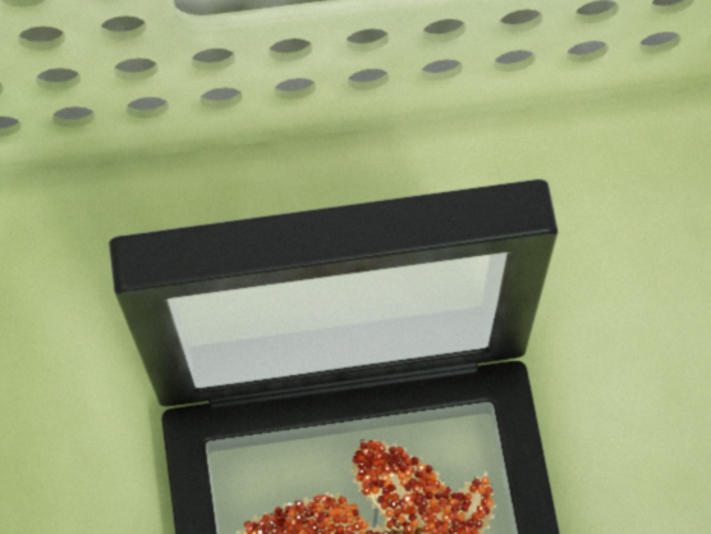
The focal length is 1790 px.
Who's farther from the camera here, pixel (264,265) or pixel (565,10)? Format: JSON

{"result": "pixel (565,10)"}

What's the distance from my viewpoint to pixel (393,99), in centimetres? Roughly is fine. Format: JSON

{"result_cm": 36}

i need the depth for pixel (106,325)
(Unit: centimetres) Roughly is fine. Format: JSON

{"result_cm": 36}

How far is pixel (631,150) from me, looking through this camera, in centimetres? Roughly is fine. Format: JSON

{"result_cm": 37}

